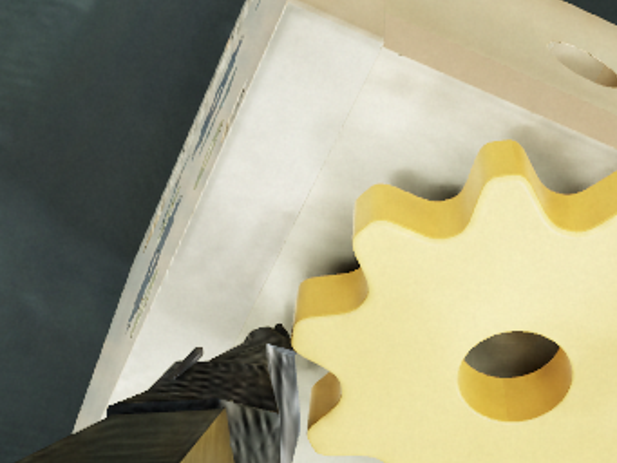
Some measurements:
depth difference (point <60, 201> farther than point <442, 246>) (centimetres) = 16.7
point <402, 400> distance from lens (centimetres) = 14.2
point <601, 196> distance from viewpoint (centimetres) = 13.2
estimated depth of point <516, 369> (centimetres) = 15.8
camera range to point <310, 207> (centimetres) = 14.7
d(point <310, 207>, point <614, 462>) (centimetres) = 4.9
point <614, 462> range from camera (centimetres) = 14.5
